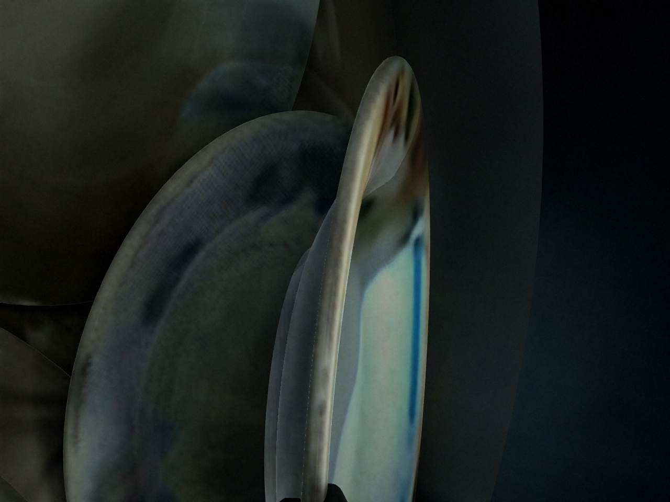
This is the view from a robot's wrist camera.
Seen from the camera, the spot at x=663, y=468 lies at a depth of 186 mm.
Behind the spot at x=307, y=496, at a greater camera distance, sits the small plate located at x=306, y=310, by 24 mm.
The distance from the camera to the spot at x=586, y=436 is 200 mm.
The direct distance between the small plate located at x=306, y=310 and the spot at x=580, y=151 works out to 114 mm.
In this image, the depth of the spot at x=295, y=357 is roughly 120 mm.
